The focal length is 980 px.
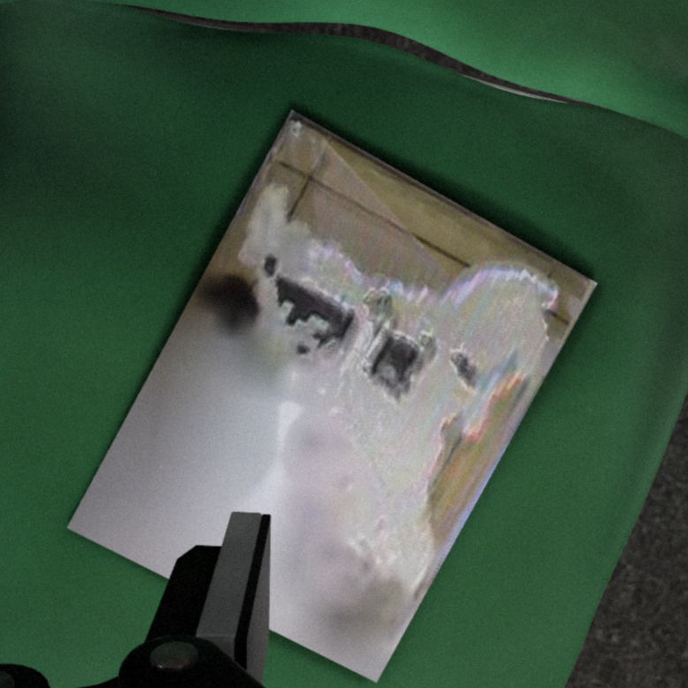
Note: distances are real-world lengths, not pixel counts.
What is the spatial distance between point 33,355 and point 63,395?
0.03 m

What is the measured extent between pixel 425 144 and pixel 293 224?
0.312 feet

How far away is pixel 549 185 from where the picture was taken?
61.6cm

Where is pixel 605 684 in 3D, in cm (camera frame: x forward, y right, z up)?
(116.7, 31.1, -40.5)

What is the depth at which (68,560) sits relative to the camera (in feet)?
1.99

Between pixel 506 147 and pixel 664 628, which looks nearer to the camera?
pixel 506 147

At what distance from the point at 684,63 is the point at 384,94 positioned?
19.6 centimetres

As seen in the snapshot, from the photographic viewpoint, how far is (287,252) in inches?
23.40

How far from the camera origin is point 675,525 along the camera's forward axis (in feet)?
3.69

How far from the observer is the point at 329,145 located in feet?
1.94

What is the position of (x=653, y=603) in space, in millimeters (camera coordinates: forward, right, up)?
(1145, 361, -303)

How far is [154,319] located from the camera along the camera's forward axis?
0.60m

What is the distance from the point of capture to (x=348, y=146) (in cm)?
59.2

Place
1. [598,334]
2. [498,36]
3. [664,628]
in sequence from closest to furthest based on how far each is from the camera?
[498,36] → [598,334] → [664,628]

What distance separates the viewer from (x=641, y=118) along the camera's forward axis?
53.9 centimetres

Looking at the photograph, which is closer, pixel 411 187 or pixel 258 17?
pixel 258 17

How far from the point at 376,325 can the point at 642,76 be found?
207 millimetres
